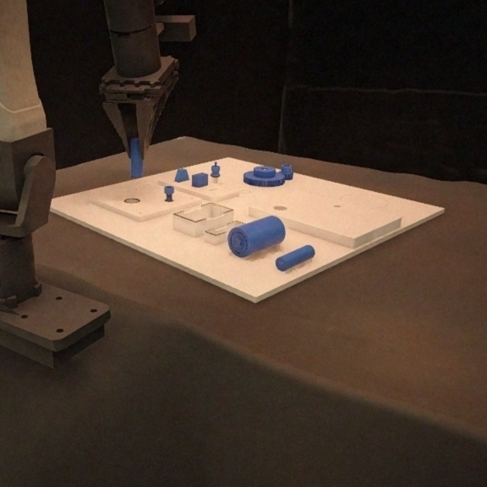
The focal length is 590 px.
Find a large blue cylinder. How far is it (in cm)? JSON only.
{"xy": [248, 243], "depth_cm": 61.2}
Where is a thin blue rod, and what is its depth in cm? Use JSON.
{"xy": [299, 256], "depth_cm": 60.0}
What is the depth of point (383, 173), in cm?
95.2
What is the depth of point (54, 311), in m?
0.493
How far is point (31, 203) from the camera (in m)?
0.478
